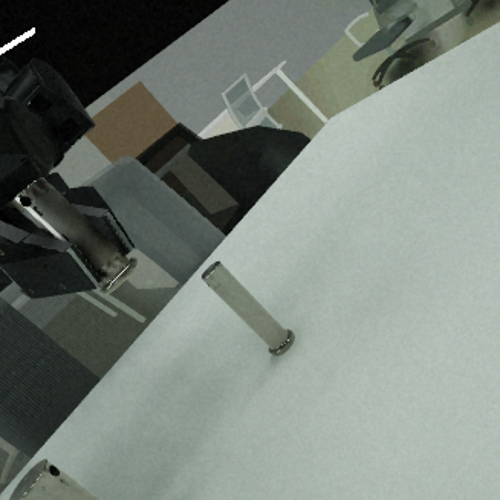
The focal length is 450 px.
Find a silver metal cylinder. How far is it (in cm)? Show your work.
Pixel: (45, 205)
Opposite edges: (29, 185), (124, 281)
Span in the image = sqrt((124 - 29)^2 + (281 - 185)^2) = 135 px
True span: about 6.4 cm
Distance = focal length * true span / span in the image = 450 * 6.4 / 135 = 21.3 cm
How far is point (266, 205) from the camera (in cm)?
55.1
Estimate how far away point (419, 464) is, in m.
0.147
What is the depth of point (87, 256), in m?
0.229
